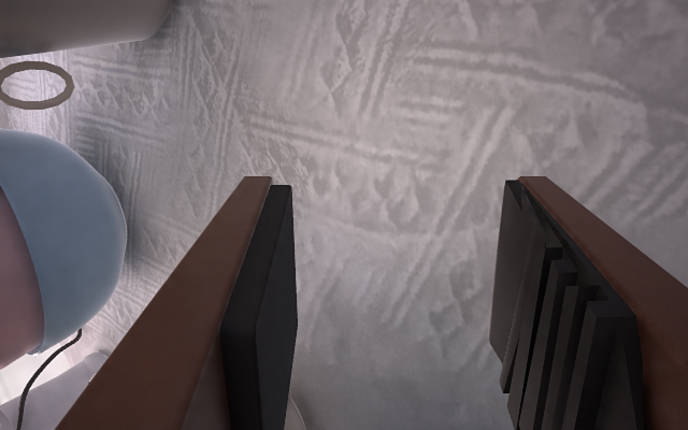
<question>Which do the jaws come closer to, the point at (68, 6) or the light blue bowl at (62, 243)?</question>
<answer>The nearer one: the point at (68, 6).</answer>
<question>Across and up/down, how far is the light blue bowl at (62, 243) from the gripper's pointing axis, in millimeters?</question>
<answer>It's 140 mm left and 73 mm down.</answer>
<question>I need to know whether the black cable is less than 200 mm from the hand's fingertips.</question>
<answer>No.</answer>
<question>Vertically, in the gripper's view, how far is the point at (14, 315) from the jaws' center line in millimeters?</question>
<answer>About 99 mm down.</answer>
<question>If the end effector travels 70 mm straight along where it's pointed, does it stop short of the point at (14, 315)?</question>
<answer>Yes.</answer>
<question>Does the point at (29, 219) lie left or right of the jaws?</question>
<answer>I'd say left.</answer>
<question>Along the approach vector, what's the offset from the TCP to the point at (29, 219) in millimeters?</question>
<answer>Roughly 144 mm.</answer>
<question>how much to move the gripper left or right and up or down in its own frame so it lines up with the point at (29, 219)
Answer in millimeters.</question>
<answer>It's 150 mm left and 59 mm down in the gripper's frame.</answer>
